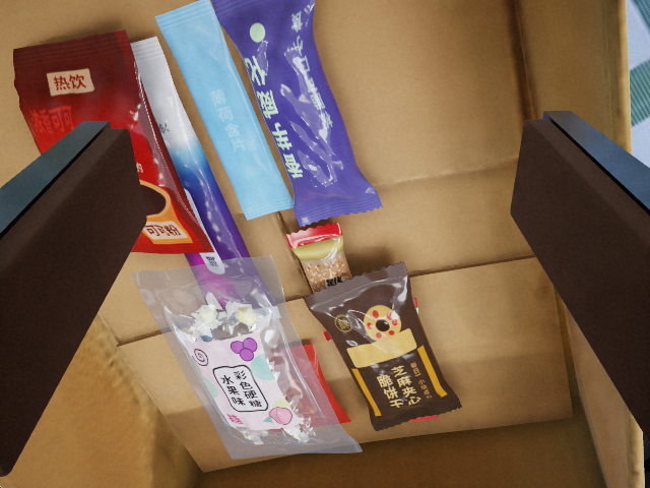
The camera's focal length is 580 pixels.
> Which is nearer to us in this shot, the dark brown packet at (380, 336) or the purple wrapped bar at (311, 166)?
purple wrapped bar
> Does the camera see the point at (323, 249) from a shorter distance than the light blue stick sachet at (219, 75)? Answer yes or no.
no
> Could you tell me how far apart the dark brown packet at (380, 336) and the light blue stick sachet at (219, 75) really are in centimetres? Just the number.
14.6
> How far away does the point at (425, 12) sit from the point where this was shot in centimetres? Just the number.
22.1
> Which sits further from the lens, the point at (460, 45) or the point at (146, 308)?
point at (146, 308)
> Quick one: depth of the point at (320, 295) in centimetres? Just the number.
28.7
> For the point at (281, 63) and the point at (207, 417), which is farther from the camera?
point at (207, 417)
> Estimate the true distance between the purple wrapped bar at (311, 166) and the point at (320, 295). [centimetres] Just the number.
7.2
